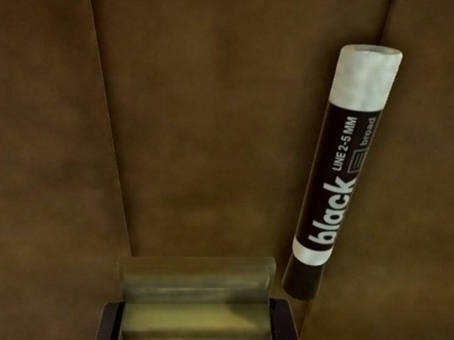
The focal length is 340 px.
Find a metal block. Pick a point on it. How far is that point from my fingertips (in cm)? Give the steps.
Where the fingertips would meet: at (195, 313), depth ≈ 10.8 cm
Metal block: at (174, 315), depth ≈ 9.6 cm
Ahead = object depth - fingertip depth = 9.6 - 10.8 = -1.2 cm
Right of the fingertips ≈ -0.6 cm
Down from the fingertips ≈ -0.3 cm
Straight-line distance = √(ahead² + right² + down²) = √((-1.2)² + (-0.6)² + (-0.3)²) = 1.4 cm
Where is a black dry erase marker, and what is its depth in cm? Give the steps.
Pixel: (319, 214)
Edge pixels: (302, 261), (374, 45)
Size in the image = √((374 - 302)² + (261 - 45)²) = 228 px
Real size ≈ 9.0 cm
Depth = focal length · real size / size in the image = 340 · 9.0 / 228 = 13.4 cm
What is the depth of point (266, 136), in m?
0.14
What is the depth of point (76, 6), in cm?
10.8
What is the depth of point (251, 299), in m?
0.10
